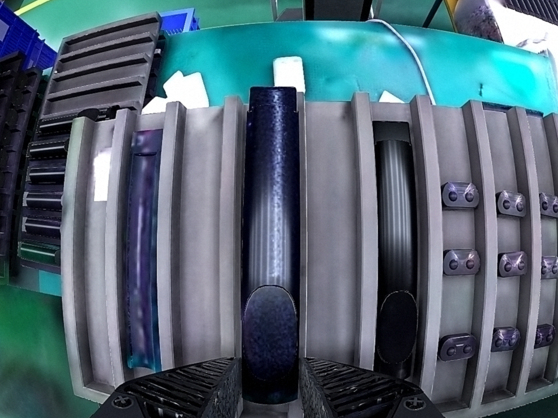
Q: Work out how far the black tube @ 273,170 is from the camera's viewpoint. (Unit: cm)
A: approximately 12 cm
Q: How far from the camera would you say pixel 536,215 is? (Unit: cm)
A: approximately 13 cm
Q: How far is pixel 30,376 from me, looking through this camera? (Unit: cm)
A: approximately 35 cm
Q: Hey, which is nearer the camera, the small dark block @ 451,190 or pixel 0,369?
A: the small dark block @ 451,190
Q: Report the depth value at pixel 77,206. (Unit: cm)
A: approximately 15 cm
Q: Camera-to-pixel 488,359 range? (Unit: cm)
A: approximately 12 cm
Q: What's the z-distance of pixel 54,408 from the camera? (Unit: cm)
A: approximately 34 cm
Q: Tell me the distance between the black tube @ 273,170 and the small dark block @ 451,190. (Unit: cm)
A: approximately 9 cm
